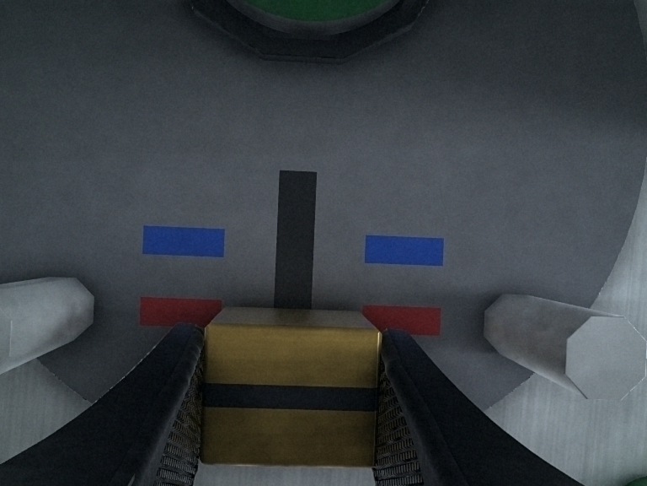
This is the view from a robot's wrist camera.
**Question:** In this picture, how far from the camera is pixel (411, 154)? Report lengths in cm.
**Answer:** 14.3 cm

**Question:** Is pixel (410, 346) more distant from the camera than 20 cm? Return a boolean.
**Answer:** false

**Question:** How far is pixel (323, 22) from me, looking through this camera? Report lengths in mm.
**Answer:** 130 mm

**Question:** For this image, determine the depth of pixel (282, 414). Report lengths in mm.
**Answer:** 111 mm

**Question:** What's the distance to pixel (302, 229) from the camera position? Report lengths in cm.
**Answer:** 14.1 cm

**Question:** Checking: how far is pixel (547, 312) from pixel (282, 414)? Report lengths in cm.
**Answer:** 4.9 cm

